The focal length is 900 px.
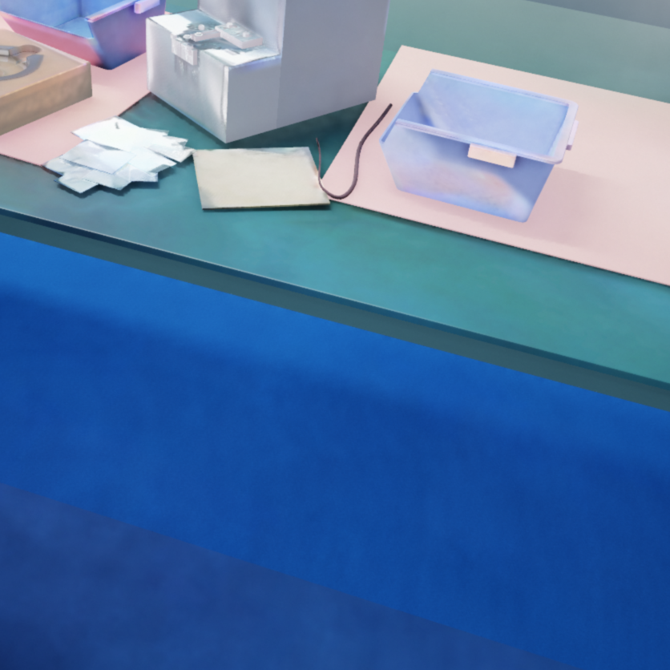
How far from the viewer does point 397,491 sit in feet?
5.13

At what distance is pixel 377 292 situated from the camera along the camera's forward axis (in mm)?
648

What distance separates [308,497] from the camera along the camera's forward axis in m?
1.53

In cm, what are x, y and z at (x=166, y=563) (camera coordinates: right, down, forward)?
(-26.2, 35.4, 139.8)

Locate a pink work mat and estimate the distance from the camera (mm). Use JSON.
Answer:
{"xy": [18, 145], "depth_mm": 750}

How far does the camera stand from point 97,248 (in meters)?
0.69

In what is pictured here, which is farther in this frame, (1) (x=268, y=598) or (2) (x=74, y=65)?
(1) (x=268, y=598)

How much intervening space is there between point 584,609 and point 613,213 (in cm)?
85.4

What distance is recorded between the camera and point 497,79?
0.97 meters

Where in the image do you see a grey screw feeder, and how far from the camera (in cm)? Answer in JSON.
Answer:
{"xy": [272, 46], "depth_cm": 77.7}

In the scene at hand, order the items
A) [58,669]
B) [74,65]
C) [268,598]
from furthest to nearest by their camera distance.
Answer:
[268,598], [58,669], [74,65]

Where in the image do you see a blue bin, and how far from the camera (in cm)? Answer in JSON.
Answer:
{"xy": [478, 147], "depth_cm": 70.3}

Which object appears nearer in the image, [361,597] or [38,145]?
[38,145]

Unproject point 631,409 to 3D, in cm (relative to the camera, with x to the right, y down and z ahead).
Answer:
(59.3, 14.8, 180.0)

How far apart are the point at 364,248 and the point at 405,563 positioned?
2.879ft

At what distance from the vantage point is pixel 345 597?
4.550ft

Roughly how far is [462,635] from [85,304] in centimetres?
101.4

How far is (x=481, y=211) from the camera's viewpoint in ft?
2.45

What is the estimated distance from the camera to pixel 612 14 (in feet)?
3.93

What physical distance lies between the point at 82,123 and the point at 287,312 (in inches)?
44.88
